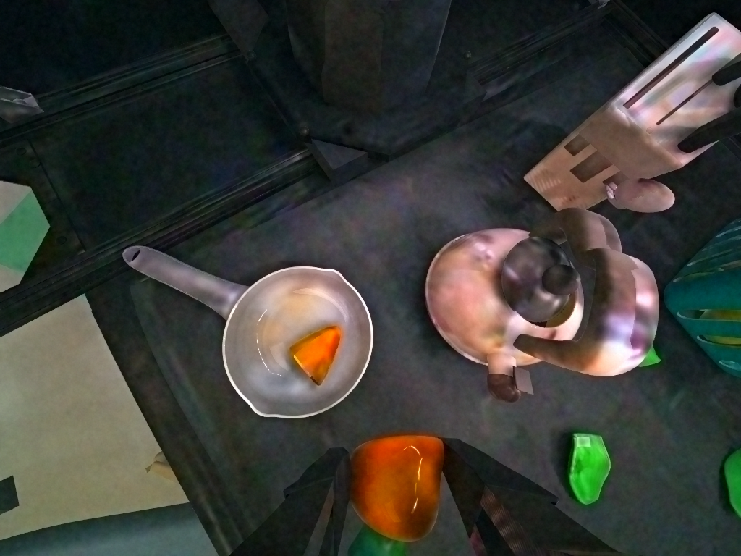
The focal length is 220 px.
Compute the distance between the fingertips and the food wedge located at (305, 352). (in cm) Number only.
9.1

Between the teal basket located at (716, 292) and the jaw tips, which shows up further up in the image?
the teal basket located at (716, 292)

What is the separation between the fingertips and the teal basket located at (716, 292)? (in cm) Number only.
33.0

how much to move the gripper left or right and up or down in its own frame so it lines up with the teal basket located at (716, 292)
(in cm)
right by 30.6 / up by 7.8

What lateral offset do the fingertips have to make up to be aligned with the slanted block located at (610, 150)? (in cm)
right by 19.0

